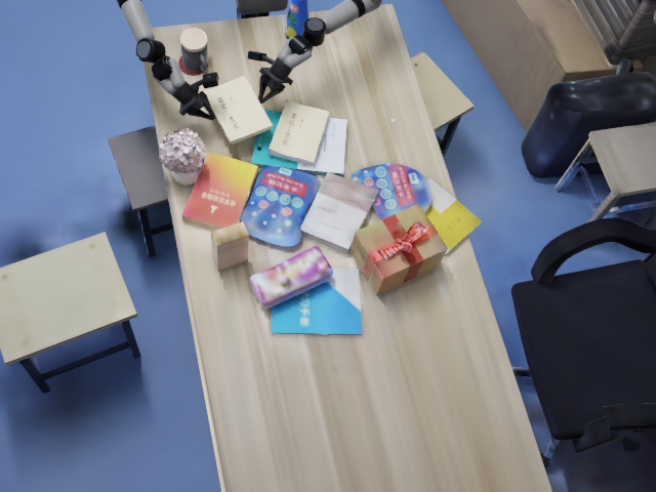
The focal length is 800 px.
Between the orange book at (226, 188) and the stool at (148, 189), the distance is 1.6 feet.
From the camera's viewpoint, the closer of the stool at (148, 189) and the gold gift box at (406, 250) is the gold gift box.
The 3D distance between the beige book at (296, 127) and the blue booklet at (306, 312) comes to 1.9 feet.
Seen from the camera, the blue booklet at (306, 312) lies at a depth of 7.2 feet.
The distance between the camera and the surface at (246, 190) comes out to 7.6 feet.
